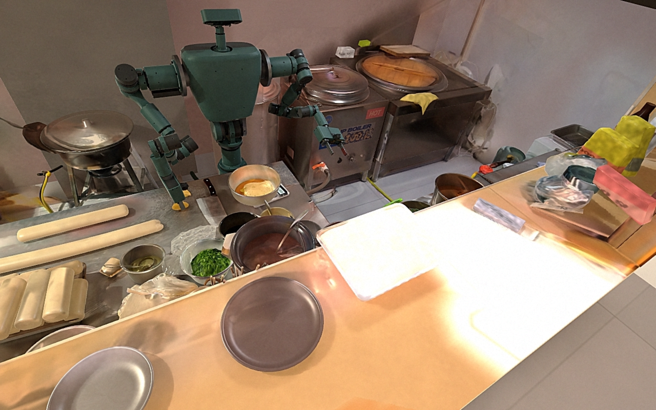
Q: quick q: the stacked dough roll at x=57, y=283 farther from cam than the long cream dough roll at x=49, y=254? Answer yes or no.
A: no
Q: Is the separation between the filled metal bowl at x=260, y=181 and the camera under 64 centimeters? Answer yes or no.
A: no
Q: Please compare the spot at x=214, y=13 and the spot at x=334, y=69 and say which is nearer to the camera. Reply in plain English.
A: Going with the spot at x=214, y=13.
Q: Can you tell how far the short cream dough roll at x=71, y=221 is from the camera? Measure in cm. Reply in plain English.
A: It's 123 centimeters away.
